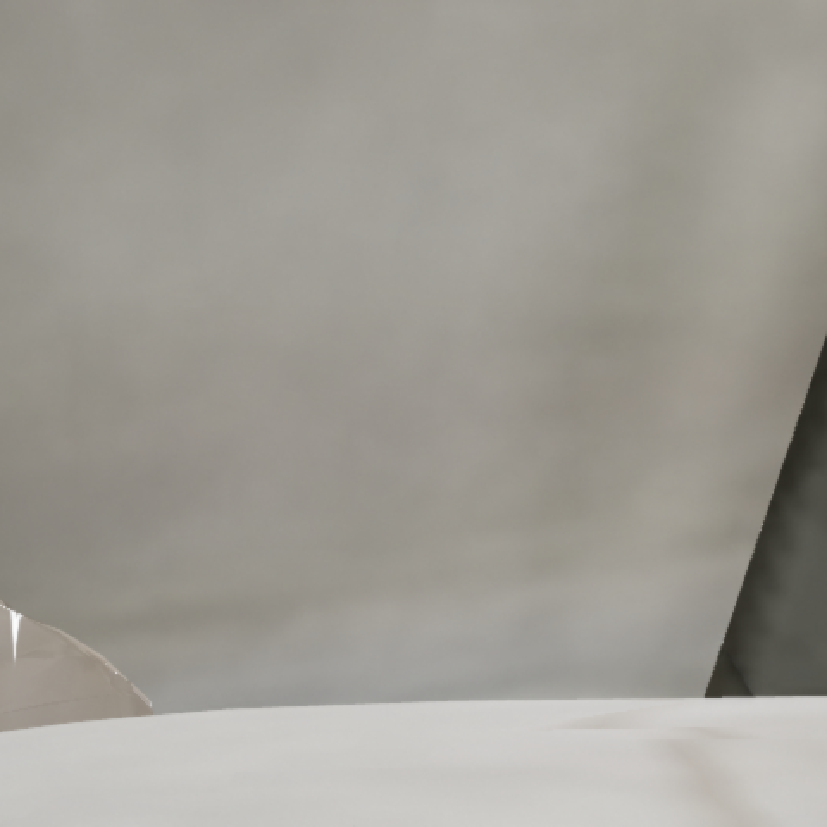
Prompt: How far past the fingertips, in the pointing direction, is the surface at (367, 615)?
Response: 0.019 meters

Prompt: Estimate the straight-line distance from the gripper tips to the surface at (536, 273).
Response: 0.030 meters

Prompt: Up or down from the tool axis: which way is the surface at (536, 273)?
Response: up

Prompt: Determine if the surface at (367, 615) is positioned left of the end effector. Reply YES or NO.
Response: YES

